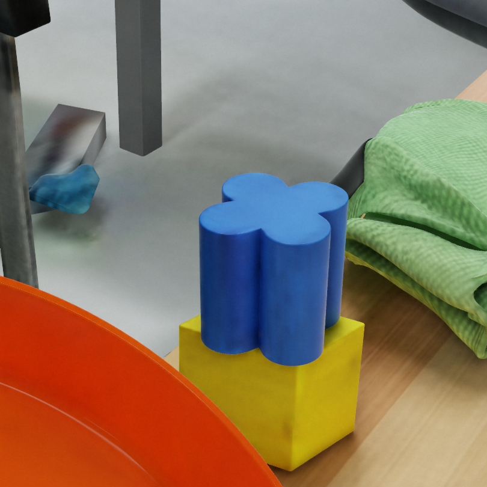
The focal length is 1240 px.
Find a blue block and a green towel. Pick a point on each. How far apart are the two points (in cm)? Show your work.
Blue block: pixel (269, 264), depth ≈ 33.1 cm
Green towel: pixel (485, 176), depth ≈ 44.8 cm
Offset in the image plane ≈ 8.3 cm
Depth offset = 44.8 - 33.1 = 11.7 cm
Straight-line distance = sqrt(offset in the image plane^2 + depth offset^2) = sqrt(8.3^2 + 11.7^2) = 14.3 cm
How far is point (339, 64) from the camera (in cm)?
202.0
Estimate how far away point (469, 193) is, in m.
0.440
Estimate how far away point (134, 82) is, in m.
1.668
